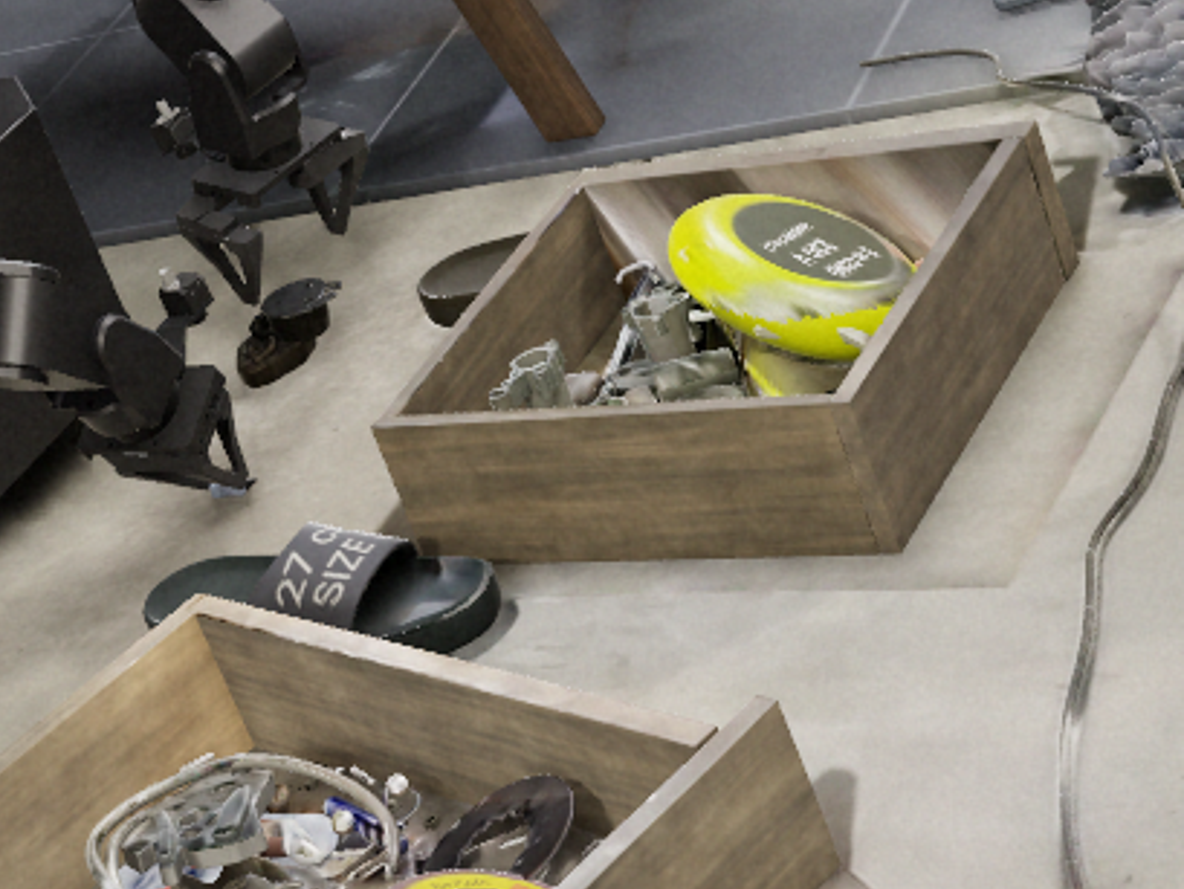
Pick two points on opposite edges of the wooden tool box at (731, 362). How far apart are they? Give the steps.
Actual span ≈ 41.2 cm
Opposite edges: (391, 401), (1035, 328)
Span in pixels = √((1035 − 391)² + (401 − 328)²) = 648 px
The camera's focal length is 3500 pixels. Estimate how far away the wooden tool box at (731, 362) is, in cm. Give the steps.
Depth = focal length × actual span ÷ span in pixels = 3500 × 41.2 ÷ 648 = 222.5 cm
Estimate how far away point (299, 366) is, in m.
2.620
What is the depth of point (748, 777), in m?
1.783
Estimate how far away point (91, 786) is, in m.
2.074
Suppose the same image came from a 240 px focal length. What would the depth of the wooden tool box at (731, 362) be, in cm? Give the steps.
Depth = focal length × actual span ÷ span in pixels = 240 × 41.2 ÷ 648 = 15.3 cm
